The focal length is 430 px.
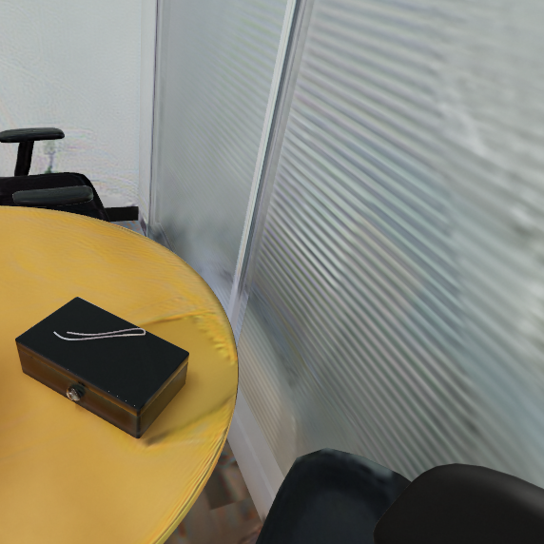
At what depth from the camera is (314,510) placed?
479 mm

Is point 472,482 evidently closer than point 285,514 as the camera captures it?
Yes

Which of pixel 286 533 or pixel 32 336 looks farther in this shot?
pixel 32 336

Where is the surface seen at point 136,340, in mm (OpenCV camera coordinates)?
(-229, 118, 698)

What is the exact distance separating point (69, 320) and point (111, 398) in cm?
17.7

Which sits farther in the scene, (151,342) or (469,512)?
(151,342)

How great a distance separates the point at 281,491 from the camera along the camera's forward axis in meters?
0.50

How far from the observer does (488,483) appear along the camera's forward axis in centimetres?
28.2

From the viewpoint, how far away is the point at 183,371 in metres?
0.71

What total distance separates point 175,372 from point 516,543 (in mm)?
505

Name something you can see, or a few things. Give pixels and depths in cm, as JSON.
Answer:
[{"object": "black box", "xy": [134, 382], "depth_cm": 62.7}]

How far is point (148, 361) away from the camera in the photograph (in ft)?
2.19

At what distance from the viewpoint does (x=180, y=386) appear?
722mm

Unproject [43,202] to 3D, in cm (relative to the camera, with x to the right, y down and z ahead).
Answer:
(-74.6, -22.2, 136.3)

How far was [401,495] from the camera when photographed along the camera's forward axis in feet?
1.02

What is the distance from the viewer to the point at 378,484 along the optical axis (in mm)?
448

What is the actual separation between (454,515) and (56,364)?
1.859 ft

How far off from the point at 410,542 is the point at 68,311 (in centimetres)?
62.9
